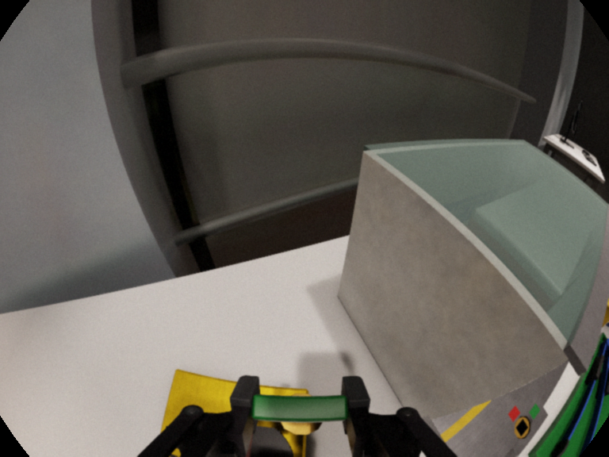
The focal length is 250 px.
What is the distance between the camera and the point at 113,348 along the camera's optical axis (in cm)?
18.4

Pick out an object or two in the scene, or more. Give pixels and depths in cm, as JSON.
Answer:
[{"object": "green block handle", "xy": [310, 418], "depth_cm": 6.6}]

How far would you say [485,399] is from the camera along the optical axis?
0.079 meters

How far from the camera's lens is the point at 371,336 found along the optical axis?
0.194m

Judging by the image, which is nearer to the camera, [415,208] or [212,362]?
[415,208]

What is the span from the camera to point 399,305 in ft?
0.478

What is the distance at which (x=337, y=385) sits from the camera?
18.0 centimetres

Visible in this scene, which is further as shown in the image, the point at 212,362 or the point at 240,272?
the point at 240,272

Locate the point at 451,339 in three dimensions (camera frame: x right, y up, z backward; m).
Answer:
(0.076, -0.058, -0.103)

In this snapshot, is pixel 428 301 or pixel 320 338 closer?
pixel 428 301

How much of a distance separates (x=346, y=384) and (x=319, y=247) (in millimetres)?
227

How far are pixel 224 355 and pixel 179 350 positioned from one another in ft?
0.153

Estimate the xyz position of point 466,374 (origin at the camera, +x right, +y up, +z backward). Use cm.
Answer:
(8.5, -7.6, -9.3)

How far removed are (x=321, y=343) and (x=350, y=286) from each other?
0.198ft

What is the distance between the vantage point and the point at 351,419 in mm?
63

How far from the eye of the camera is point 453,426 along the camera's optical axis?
0.115 m

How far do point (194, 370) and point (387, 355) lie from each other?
0.170 metres

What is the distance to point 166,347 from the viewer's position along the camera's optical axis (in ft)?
0.648
